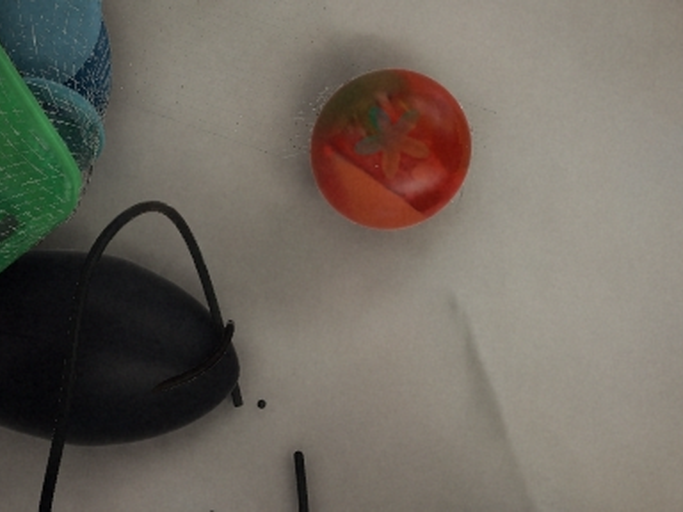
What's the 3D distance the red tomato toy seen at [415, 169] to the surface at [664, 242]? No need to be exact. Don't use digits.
Eleven centimetres.
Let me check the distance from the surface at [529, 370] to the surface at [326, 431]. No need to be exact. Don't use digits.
Eight centimetres.
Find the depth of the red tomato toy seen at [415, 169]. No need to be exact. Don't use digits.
Forty centimetres.
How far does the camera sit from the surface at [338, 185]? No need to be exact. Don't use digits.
Forty centimetres.
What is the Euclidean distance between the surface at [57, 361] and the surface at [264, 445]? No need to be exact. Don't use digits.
Nine centimetres.
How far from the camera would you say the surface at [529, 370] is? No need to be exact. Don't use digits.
Forty-four centimetres.
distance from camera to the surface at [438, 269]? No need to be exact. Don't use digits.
Forty-four centimetres.
